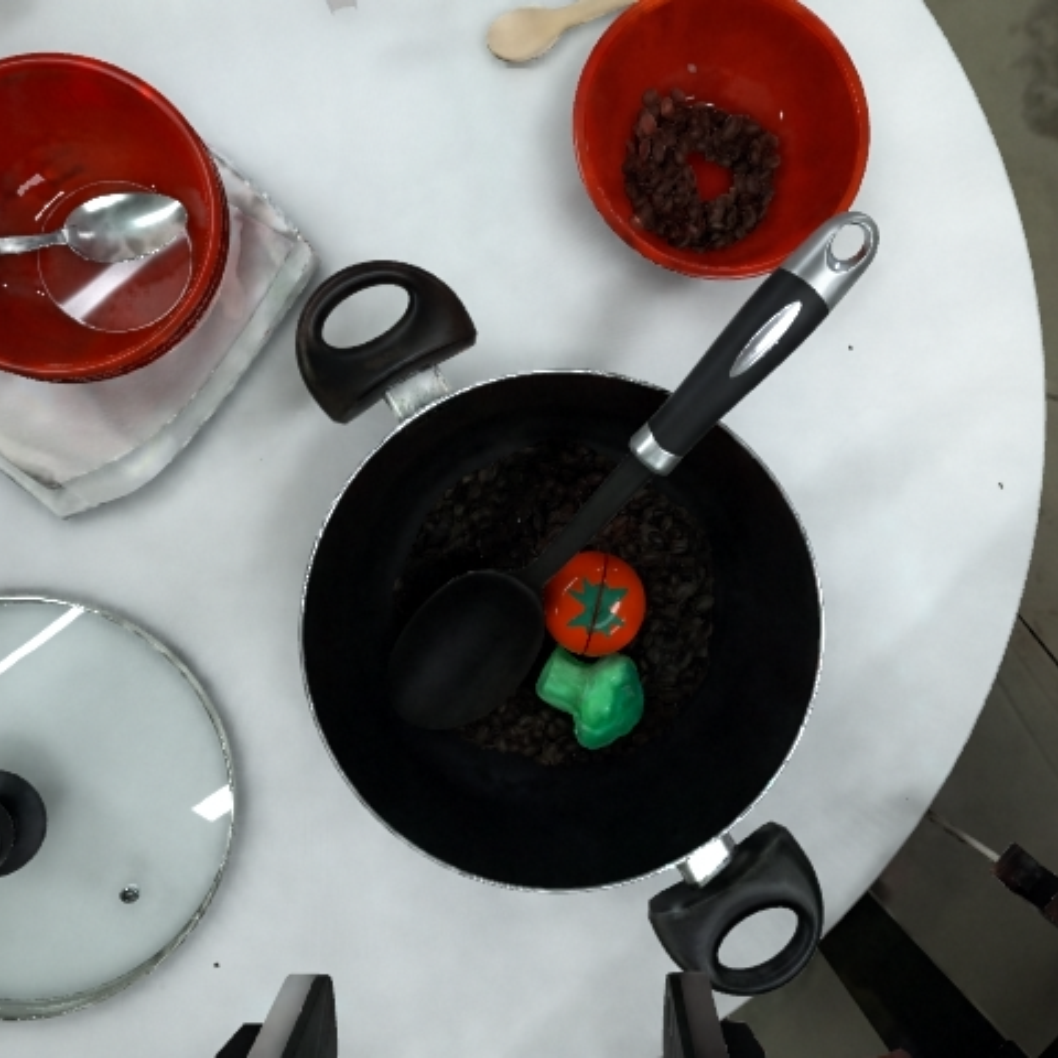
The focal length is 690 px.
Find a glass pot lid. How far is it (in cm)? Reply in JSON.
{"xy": [36, 790], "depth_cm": 38.1}
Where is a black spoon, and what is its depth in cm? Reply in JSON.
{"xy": [508, 620], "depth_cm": 40.4}
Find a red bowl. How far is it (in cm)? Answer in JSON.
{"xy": [719, 49], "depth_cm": 40.1}
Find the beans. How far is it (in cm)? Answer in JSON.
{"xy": [666, 655], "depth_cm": 41.8}
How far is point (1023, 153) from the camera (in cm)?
118.5
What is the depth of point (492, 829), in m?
0.364
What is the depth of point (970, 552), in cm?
43.7
